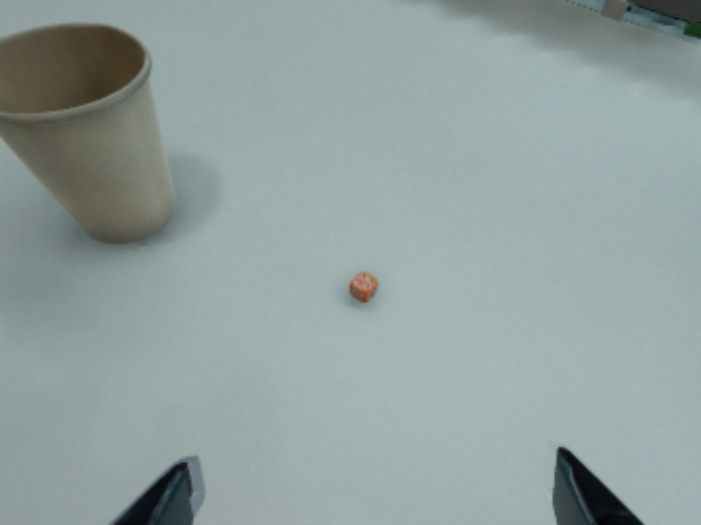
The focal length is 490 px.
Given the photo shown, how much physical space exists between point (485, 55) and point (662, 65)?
0.174 m

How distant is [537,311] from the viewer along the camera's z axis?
0.264 m

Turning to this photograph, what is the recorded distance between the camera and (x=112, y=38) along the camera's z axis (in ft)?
0.846

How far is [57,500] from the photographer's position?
211 millimetres

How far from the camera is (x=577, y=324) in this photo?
25.9cm

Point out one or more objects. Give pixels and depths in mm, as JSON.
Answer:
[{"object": "brown paper cup", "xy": [125, 188], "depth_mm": 259}]

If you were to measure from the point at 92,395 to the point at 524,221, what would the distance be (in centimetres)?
25.4

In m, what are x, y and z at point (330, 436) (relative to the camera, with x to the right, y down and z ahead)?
(-0.008, 0.078, 0.224)

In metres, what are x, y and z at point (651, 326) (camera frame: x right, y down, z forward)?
(0.170, 0.036, 0.258)

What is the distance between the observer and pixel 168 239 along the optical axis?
29.5 cm

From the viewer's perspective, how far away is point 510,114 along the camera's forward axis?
1.238 feet

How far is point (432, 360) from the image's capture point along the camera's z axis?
0.810 feet

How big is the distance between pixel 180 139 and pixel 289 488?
0.243 m

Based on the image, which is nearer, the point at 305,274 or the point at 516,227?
the point at 305,274

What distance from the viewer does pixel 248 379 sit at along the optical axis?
9.51 inches

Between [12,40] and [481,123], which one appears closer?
[12,40]

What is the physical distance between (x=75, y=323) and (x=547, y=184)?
0.294 metres

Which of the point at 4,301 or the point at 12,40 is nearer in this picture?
the point at 12,40
